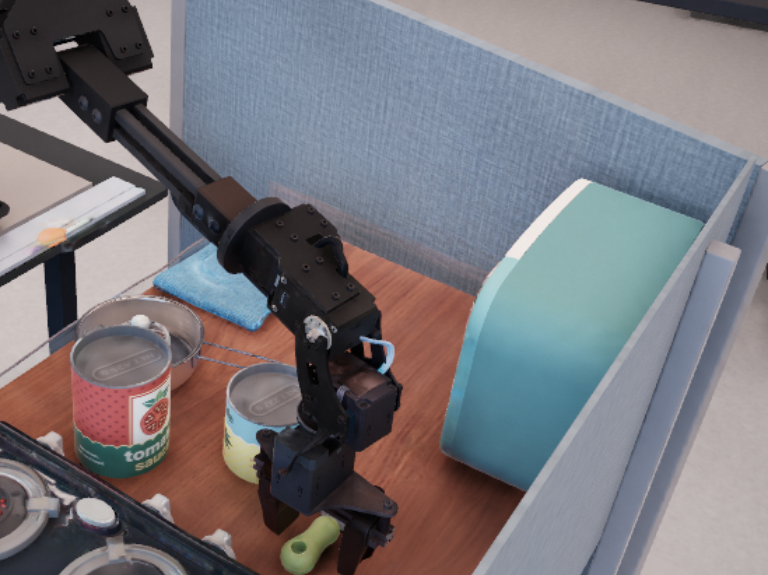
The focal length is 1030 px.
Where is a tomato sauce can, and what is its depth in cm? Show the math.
Location: (130, 405)
Edge pixels: (121, 324), (121, 478)
Size in pixels = 478 - 324 = 154 px
Actual size ≈ 10.3 cm
Depth = focal length * actual size / size in pixels = 1030 * 10.3 / 154 = 68.9 cm
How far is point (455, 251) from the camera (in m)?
0.990
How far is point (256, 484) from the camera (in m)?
0.707
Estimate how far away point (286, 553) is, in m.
0.639
